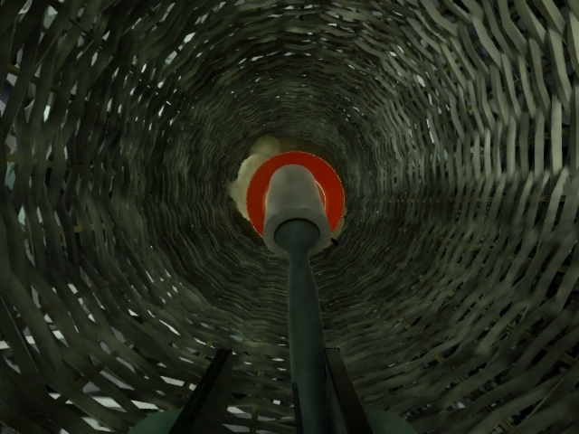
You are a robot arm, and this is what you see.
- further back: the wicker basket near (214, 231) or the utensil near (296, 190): The wicker basket
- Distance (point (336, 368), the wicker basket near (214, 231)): 18.1 centimetres
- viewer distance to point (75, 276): 8.4 centimetres
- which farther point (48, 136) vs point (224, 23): Point (224, 23)
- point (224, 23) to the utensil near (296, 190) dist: 12.4 centimetres
